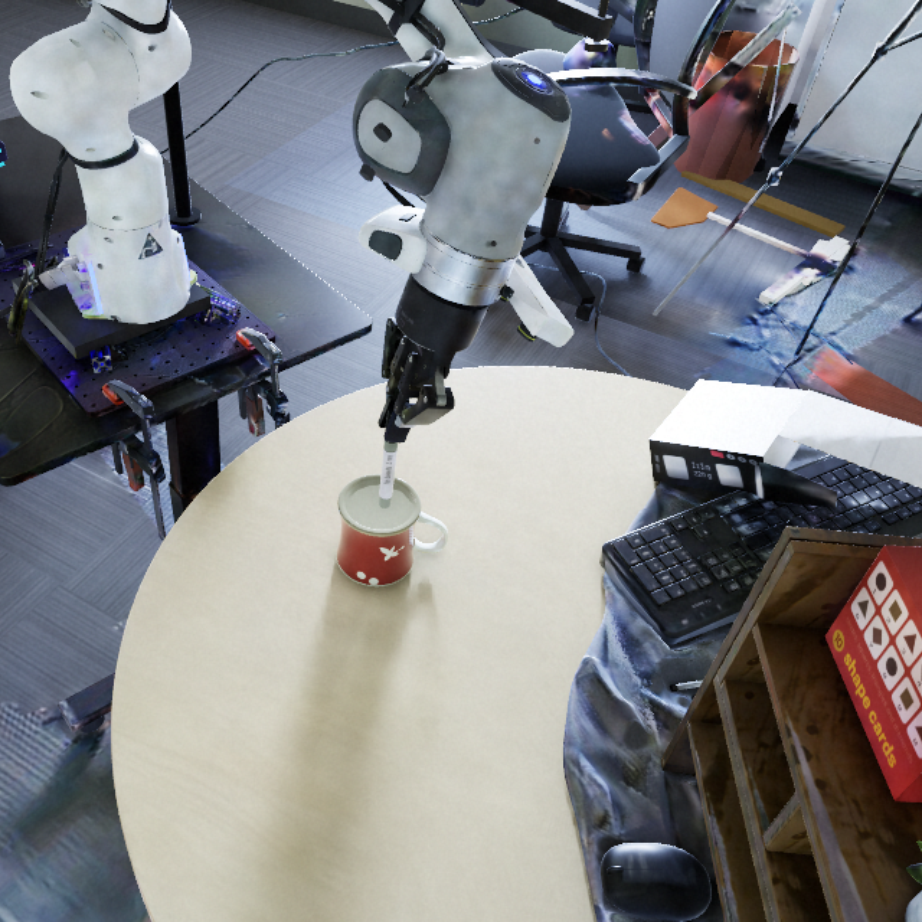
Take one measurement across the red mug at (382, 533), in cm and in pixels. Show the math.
Physical size ~ 12.8 cm
Opposite edges: (346, 484), (409, 570)
Apparent size = sqrt((409 - 346)**2 + (570 - 484)**2) = 107 px
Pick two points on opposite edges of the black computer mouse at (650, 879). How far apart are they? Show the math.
Physical size ~ 9.5 cm
Opposite edges: (601, 872), (711, 888)
Apparent size = sqrt((711 - 601)**2 + (888 - 872)**2) = 111 px
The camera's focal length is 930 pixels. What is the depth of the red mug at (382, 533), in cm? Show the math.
Depth = focal length * physical size / apparent size = 930 * 12.8 / 107 = 111.3 cm
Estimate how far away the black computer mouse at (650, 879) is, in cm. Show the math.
Depth = focal length * physical size / apparent size = 930 * 9.5 / 111 = 79.6 cm
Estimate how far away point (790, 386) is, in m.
2.54
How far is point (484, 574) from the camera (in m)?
1.10
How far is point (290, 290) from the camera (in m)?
1.49
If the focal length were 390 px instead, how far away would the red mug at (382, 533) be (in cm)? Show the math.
Depth = focal length * physical size / apparent size = 390 * 12.8 / 107 = 46.7 cm
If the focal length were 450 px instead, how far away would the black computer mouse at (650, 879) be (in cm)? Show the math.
Depth = focal length * physical size / apparent size = 450 * 9.5 / 111 = 38.5 cm
